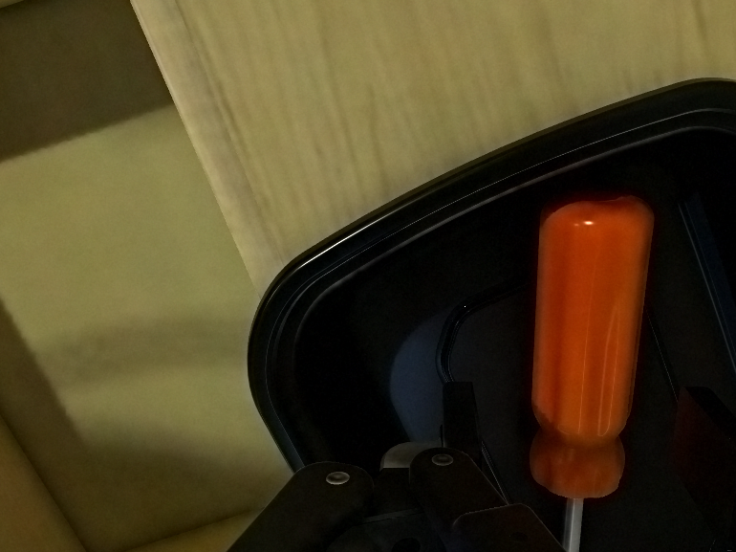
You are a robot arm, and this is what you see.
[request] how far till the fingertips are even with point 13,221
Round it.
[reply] Roughly 20 centimeters.
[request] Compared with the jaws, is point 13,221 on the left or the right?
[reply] Left.
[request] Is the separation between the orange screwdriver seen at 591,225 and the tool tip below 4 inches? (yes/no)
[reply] Yes.
